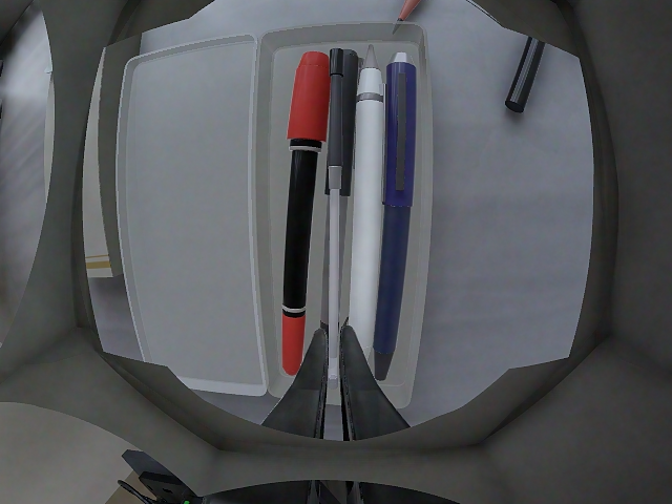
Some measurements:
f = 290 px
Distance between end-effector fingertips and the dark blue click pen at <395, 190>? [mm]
about 60 mm
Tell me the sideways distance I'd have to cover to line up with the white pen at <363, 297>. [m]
0.012 m right
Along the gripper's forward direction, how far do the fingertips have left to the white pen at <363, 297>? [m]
about 0.014 m
